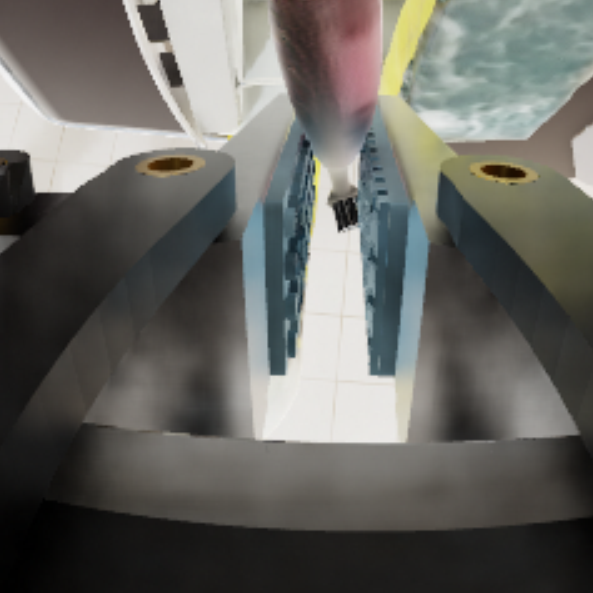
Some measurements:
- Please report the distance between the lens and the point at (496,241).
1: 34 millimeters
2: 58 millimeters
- 1
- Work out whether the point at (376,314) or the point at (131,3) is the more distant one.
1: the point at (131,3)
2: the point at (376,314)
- 1
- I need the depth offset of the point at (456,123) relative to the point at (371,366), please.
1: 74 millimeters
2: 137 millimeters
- 2
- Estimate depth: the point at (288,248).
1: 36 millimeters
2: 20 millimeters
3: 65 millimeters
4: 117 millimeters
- 3
